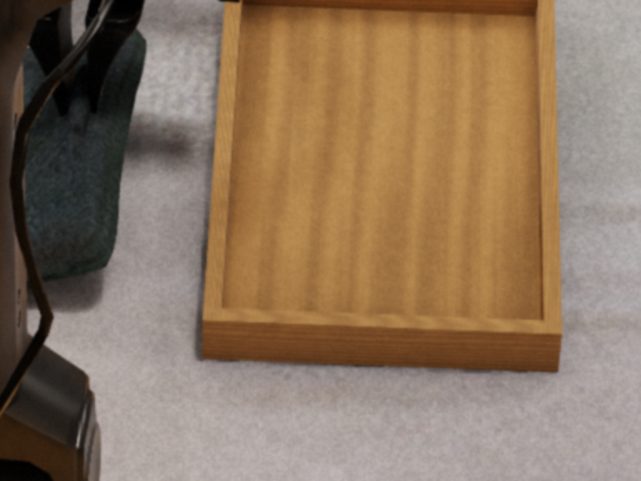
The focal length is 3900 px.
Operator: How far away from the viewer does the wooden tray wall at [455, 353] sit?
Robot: About 1.75m
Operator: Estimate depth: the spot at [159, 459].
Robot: About 1.71m
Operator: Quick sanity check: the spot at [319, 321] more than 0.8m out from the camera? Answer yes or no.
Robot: Yes
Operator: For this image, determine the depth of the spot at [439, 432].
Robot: About 1.73m
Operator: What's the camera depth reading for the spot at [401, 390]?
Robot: About 1.75m
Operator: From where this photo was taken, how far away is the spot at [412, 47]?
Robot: About 1.89m
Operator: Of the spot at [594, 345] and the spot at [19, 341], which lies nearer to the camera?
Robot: The spot at [19, 341]
